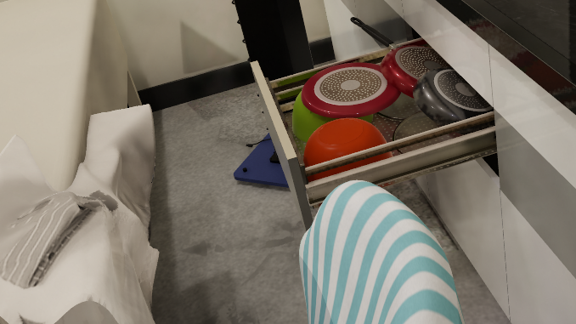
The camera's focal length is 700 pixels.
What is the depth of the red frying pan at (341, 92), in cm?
181.7
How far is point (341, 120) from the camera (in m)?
1.69
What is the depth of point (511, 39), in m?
1.24
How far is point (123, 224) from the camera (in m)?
1.47
